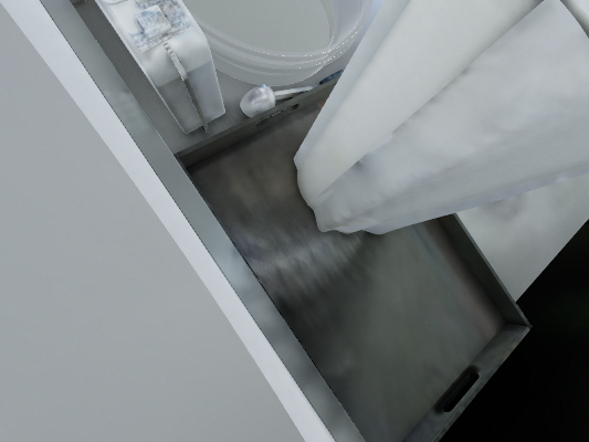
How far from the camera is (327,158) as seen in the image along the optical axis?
0.251 meters

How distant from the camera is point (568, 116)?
0.314ft

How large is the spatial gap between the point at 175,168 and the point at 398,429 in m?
0.370

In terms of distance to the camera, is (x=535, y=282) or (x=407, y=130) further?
(x=535, y=282)

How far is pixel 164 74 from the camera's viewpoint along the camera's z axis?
22.7 centimetres

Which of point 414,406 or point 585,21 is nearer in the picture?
point 585,21

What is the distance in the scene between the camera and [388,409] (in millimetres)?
325

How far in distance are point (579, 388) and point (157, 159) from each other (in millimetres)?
512

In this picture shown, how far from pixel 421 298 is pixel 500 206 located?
0.692 feet

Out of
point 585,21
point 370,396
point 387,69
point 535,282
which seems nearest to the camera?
point 585,21

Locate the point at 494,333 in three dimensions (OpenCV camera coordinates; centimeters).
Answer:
(27.6, 15.5, 37.8)

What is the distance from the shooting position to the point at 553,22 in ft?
0.278

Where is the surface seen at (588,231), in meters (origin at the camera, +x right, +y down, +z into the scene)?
(0.609, 0.022, 0.558)

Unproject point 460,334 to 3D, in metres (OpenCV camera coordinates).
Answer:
(0.220, 0.150, 0.365)

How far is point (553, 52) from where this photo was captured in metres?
0.089

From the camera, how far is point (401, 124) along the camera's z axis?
157 mm

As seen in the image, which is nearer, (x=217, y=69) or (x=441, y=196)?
(x=441, y=196)

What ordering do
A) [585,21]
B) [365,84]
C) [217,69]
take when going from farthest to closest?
[217,69]
[365,84]
[585,21]

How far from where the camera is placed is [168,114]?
33.6 cm

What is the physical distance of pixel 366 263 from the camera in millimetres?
353

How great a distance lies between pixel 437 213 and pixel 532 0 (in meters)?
0.179

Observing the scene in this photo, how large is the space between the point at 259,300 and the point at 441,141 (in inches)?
6.58
